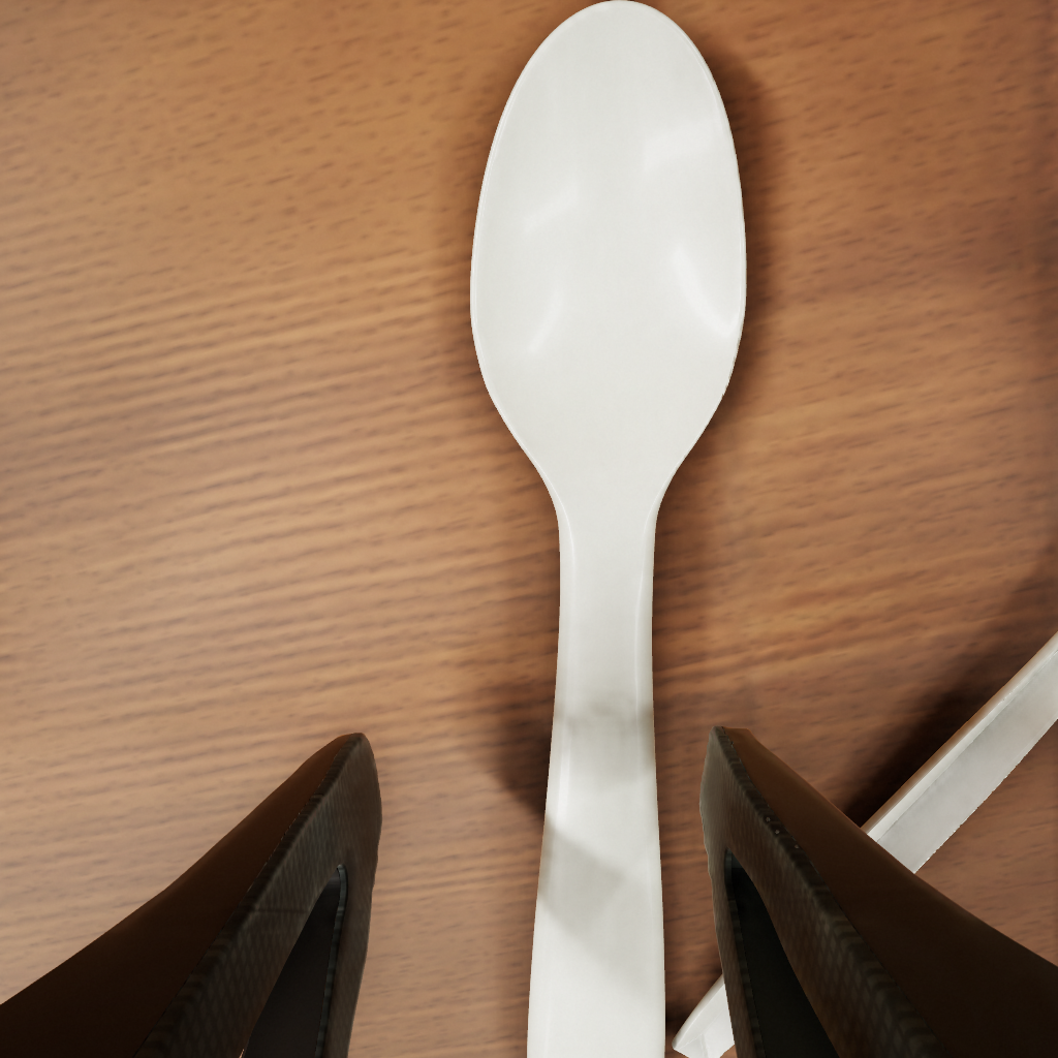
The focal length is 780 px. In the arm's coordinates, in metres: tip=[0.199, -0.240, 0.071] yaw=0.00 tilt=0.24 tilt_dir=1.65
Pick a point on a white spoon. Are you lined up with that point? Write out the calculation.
White spoon: pixel (592, 152)
Going straight down, the gripper lands at: (544, 697)
Error right in the picture ≈ 0.007 m
Error up in the picture ≈ 0.073 m
Picture right, in the arm's axes = (cos(yaw), sin(yaw)) = (cos(0.00), sin(0.00)) = (1.000, 0.000)
Picture up, in the arm's axes = (-sin(yaw), cos(yaw)) = (0.000, 1.000)
Move = error right × picture right + error up × picture up = 0.007 × (1.000, 0.000) + 0.073 × (0.000, 1.000) = (0.007, 0.073) m
Goal = tip + move = (0.199, -0.240) + (0.007, 0.073) = (0.206, -0.167) m
Distance to move = √(0.007² + 0.073²) = 0.073 m
Lined up (within 0.02 m)? 0.073 ≥ 0.02, so no
